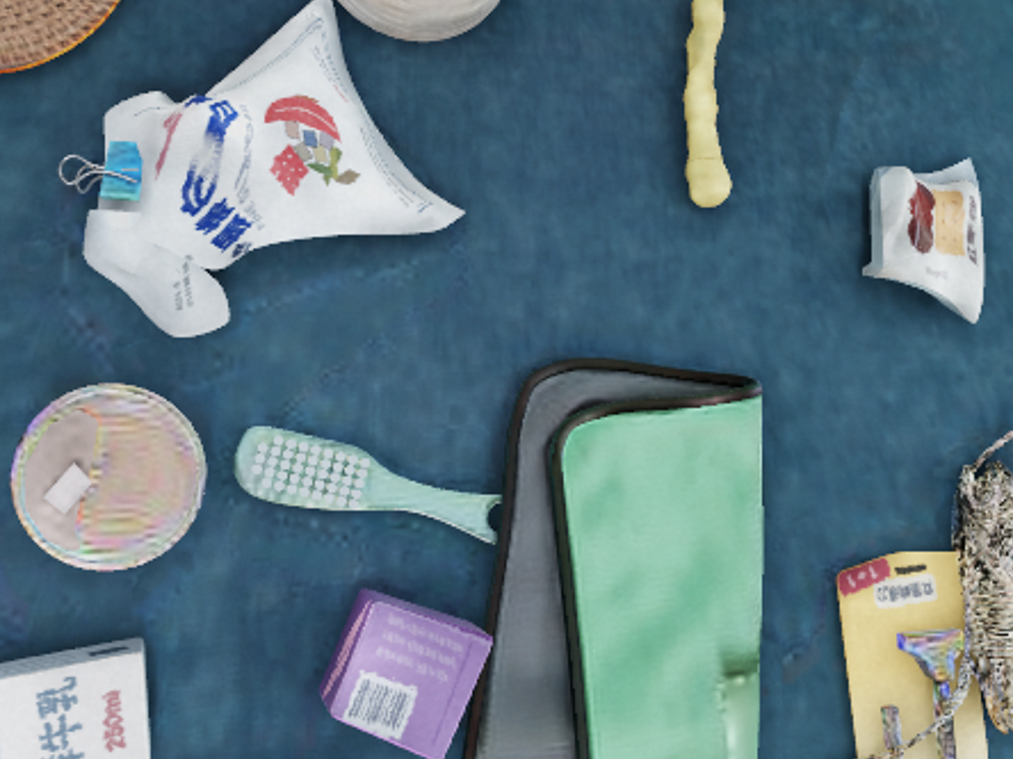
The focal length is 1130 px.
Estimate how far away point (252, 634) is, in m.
0.594
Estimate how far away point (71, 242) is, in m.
0.580
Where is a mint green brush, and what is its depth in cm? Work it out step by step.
Pixel: (334, 477)
Edges: (235, 457), (490, 508)
Apparent span = √((490 - 235)² + (508 - 457)²) = 260 px
True span ≈ 14.1 cm
Distance = focal length × true span / apparent span = 1130 × 14.1 / 260 = 61.3 cm
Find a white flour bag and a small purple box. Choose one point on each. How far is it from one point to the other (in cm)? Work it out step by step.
White flour bag: pixel (265, 137), depth ≈ 55.0 cm
Small purple box: pixel (379, 659), depth ≈ 56.3 cm
Gap across the image ≈ 26.4 cm
Depth gap = 56.3 - 55.0 = 1.3 cm
Distance = √(gap across the image² + depth gap²) = √(26.4² + 1.3²) = 26.4 cm
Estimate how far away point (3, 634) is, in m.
0.561
